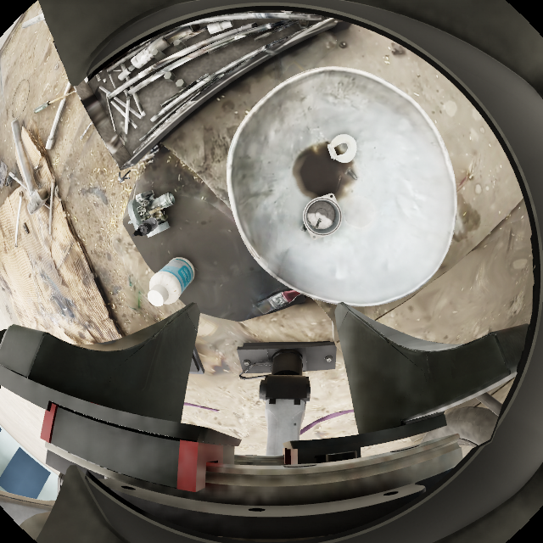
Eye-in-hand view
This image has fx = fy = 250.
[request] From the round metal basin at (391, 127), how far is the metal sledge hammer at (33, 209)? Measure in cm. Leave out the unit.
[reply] 78.0
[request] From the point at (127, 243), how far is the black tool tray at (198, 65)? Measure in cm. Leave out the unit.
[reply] 38.4
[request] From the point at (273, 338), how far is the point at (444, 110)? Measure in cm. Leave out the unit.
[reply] 54.2
